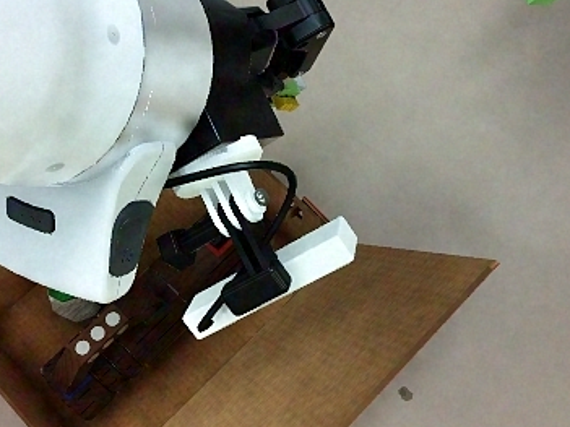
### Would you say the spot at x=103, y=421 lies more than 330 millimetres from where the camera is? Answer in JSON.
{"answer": true}

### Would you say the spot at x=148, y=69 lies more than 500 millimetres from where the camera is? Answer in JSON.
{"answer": false}

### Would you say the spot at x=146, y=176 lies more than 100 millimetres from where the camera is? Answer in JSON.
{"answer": true}

